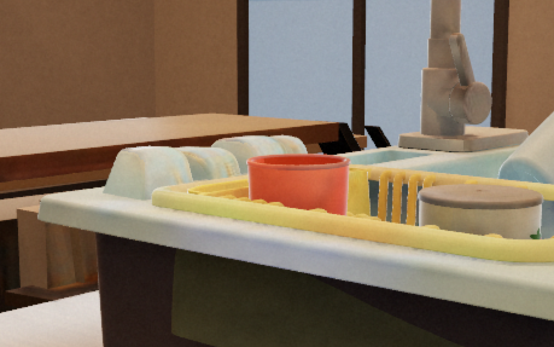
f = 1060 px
How far away does the yellow dish rack at (202, 198) sit from the point where this was shot?
Answer: About 42.5cm from the camera.
Let me know the depth of the toy sink at (237, 271).
Answer: 42.2cm.
Range to point (420, 318)?
Answer: Point (420, 318) sits about 36.6cm away.
Please give distance of point (452, 342) from the yellow dish rack at (202, 198).
Answer: That's roughly 12.0cm.
Kindly provide the distance between point (86, 169) and the toy sink at (237, 271).
Answer: Approximately 30.5cm.
What's the distance from my viewpoint to point (22, 173)?
Answer: Estimated at 66.5cm.
